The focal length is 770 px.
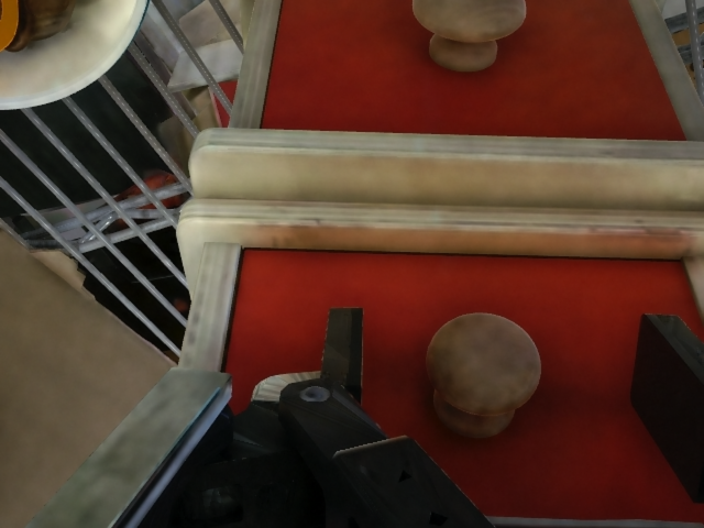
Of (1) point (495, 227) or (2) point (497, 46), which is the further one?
(2) point (497, 46)

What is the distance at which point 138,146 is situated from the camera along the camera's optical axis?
78.4 cm

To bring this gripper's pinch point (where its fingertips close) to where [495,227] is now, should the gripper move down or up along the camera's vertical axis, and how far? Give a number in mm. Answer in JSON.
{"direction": "up", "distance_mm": 28}

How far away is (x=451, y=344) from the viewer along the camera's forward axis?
0.156 m

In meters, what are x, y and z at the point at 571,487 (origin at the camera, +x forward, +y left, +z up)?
(0.159, -0.045, -0.046)

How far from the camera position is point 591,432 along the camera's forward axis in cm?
16.7

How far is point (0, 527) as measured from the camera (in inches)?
14.99

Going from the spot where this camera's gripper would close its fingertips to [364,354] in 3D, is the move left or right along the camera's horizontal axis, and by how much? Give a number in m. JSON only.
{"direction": "left", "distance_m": 0.029}

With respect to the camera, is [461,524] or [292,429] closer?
[461,524]

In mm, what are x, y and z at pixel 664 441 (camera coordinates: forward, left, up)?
(148, -61, -34)

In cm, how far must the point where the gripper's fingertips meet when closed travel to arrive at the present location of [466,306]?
2.1

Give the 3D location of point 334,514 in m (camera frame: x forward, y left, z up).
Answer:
(0.101, 0.002, -0.033)

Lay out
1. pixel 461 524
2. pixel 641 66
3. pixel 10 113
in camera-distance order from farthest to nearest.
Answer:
pixel 10 113
pixel 641 66
pixel 461 524

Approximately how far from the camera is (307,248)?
0.203 m

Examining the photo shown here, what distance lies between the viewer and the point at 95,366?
41.8 cm

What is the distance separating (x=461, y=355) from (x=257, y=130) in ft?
0.271

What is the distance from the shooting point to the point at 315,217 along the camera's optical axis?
19.8 cm

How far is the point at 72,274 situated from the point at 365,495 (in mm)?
344

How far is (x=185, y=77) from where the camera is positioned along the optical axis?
61.3cm

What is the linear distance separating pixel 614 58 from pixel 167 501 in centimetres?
19.2

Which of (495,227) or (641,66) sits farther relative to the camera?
(641,66)

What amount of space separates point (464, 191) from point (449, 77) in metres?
0.044

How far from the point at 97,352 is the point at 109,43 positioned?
0.739 feet

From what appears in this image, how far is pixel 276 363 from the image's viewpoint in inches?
7.04

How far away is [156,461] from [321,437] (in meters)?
0.024

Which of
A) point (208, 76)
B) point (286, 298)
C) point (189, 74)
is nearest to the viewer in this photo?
point (286, 298)

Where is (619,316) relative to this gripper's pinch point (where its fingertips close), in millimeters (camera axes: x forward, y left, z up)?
(18, -34, 5)
